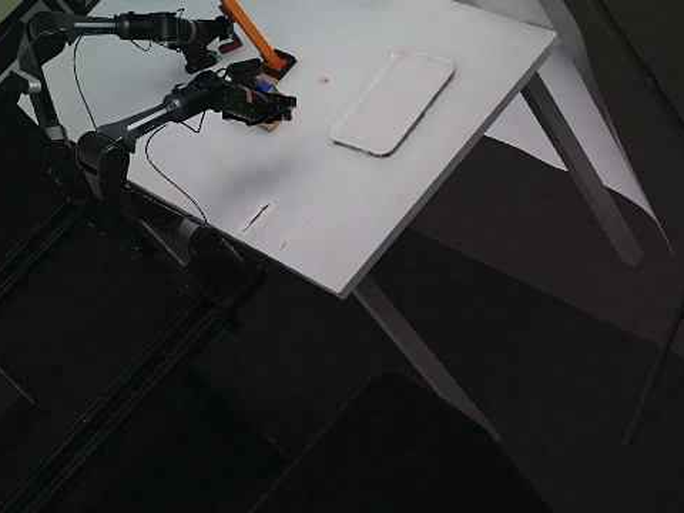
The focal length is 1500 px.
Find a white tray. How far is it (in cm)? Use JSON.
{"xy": [379, 131], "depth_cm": 308.7}
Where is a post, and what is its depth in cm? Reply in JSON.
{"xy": [245, 27], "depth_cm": 328.6}
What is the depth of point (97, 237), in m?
3.34
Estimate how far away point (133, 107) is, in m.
3.57
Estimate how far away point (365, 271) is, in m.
2.89
